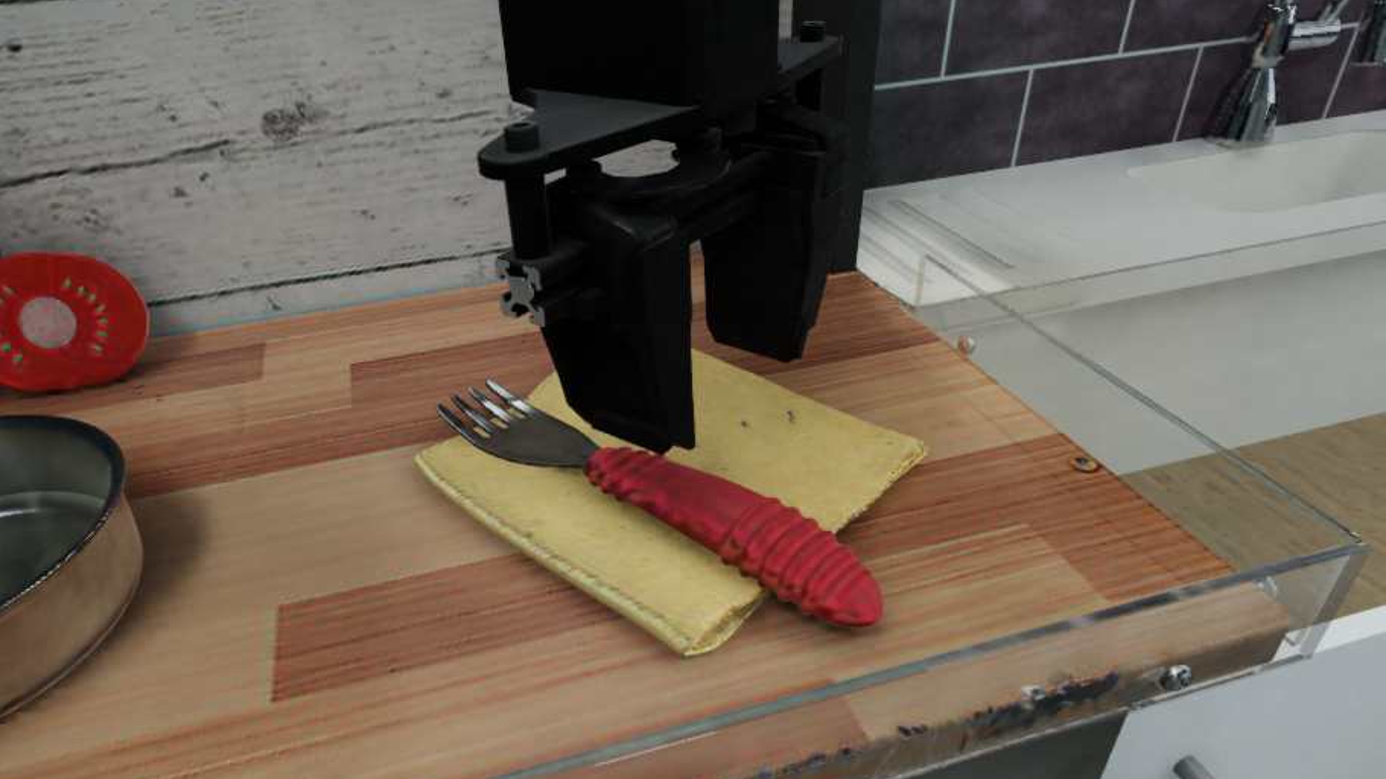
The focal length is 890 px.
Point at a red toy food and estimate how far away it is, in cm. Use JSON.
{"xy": [82, 309], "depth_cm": 31.0}
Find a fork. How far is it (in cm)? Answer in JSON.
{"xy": [840, 594], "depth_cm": 19.5}
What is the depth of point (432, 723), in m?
0.19
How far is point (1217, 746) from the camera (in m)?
0.36
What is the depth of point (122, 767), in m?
0.18
